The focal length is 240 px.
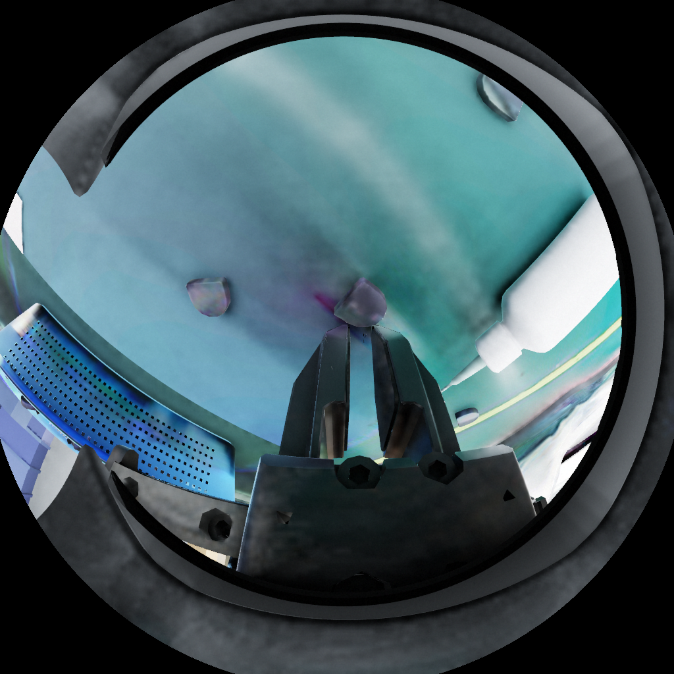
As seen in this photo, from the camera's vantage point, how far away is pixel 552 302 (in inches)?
2.43

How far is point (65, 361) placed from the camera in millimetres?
105

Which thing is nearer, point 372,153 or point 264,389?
point 372,153

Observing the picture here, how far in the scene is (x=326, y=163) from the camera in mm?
63

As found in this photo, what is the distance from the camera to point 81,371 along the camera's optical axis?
11.6 cm

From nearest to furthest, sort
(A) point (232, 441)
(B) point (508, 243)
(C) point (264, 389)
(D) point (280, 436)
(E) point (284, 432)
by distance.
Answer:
(E) point (284, 432) < (B) point (508, 243) < (C) point (264, 389) < (D) point (280, 436) < (A) point (232, 441)

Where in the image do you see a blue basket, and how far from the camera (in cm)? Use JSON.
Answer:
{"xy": [224, 480], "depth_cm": 17.0}

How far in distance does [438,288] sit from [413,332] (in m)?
0.024

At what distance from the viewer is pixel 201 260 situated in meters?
0.084

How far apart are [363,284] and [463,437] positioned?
178mm

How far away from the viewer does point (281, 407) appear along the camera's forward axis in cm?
14.8

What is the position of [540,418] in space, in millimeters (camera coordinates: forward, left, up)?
(162, -191, -76)

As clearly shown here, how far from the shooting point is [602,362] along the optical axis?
125 millimetres

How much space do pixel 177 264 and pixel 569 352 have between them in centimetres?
23.9

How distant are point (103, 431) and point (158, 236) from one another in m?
0.152

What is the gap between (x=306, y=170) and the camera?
64 mm

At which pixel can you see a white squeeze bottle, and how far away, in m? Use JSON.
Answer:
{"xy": [567, 268], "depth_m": 0.056}

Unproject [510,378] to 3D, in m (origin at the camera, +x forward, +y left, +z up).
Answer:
(0.130, -0.114, -0.027)
